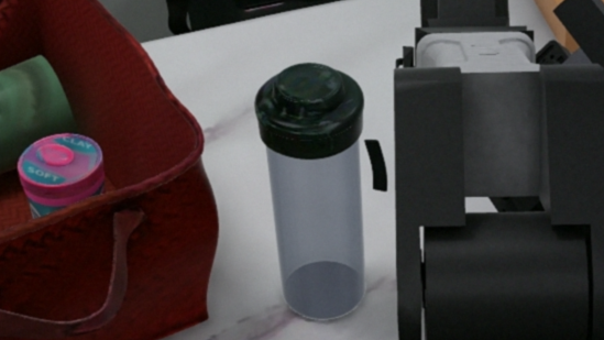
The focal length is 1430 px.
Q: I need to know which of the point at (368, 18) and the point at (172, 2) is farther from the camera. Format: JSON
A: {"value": "point at (172, 2)"}
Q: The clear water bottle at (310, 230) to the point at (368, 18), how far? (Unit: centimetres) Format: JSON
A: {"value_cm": 43.5}
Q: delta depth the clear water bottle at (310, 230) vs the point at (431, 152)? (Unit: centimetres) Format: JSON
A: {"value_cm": 46.1}
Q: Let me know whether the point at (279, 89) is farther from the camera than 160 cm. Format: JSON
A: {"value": false}
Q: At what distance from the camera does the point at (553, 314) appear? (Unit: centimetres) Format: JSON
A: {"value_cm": 58.5}
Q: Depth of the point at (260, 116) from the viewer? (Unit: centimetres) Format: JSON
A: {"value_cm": 101.3}
